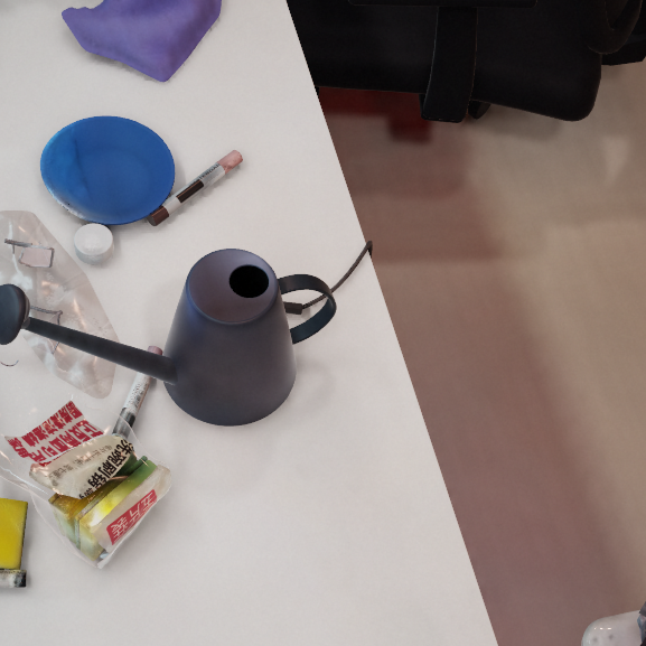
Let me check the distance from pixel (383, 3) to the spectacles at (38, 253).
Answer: Approx. 0.79 m
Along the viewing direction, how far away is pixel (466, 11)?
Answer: Approx. 2.37 m
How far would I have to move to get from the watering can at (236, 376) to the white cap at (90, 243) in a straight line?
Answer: Approx. 0.27 m
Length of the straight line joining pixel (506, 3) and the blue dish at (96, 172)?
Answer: Approx. 0.75 m
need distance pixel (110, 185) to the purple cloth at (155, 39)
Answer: Approx. 0.22 m
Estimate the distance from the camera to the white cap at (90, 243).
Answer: Approx. 1.80 m
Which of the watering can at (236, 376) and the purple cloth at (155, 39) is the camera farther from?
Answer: The purple cloth
